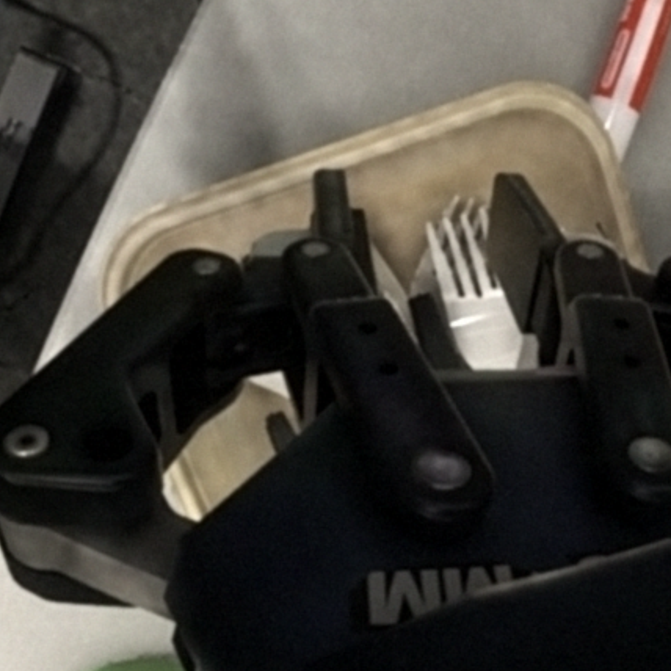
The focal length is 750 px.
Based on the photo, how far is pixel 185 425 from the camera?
12.2 cm

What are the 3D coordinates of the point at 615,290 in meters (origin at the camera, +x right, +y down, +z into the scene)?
(0.046, -0.006, 0.119)

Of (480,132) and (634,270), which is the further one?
(480,132)

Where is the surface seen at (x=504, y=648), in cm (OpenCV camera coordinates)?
(1.1, 2.0, 4.4)

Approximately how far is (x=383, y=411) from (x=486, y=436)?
15mm

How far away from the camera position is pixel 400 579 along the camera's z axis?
0.248 feet

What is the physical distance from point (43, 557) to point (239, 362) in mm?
51

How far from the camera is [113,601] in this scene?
9.5cm

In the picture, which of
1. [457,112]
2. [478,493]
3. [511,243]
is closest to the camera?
[478,493]

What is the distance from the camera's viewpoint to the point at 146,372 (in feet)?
0.339

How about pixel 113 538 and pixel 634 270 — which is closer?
pixel 113 538

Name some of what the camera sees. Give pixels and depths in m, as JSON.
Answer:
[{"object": "white fork", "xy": [489, 319], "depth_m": 0.243}]

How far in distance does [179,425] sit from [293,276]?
0.031m

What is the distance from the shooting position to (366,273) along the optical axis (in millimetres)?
235

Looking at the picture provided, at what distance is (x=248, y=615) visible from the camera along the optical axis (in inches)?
2.81

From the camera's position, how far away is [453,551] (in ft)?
0.259

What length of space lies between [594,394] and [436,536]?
30 mm

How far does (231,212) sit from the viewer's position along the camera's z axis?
0.200 m
